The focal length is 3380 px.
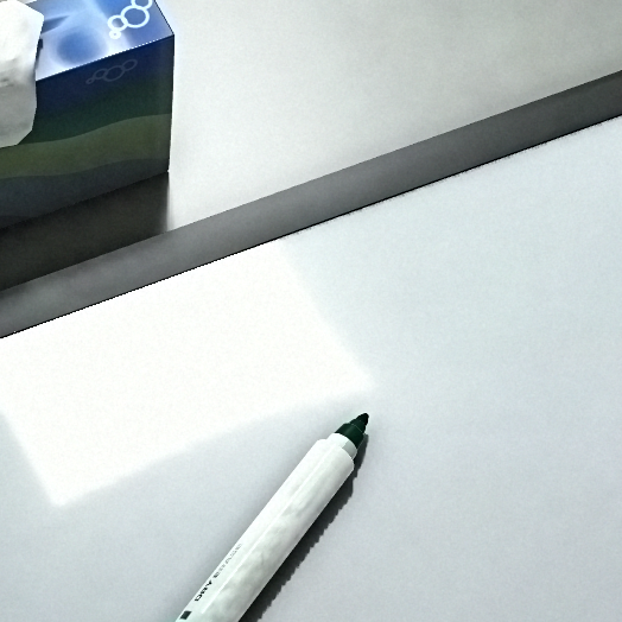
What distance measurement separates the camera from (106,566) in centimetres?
127.9

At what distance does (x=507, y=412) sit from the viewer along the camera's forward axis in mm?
1326

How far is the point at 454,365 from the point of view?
1.34 meters

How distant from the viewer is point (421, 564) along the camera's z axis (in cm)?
128.8

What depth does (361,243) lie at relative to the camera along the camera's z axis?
1365mm

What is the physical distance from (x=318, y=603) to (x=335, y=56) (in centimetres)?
27.1

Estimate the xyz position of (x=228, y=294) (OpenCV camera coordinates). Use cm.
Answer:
(-3.3, -0.6, 134.8)

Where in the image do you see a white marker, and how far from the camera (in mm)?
(216, 601), 1255 mm

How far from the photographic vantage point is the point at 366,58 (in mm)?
1436

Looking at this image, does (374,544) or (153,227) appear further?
(153,227)

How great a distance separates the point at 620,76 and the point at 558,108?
1.26 inches

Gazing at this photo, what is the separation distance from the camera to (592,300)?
1.36m

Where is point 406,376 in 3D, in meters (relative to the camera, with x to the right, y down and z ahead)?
(0.038, 0.026, 1.332)

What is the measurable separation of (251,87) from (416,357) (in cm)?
15.8

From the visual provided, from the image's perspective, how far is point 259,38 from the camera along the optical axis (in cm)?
143.8

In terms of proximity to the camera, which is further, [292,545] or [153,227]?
[153,227]

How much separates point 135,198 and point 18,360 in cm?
10.2
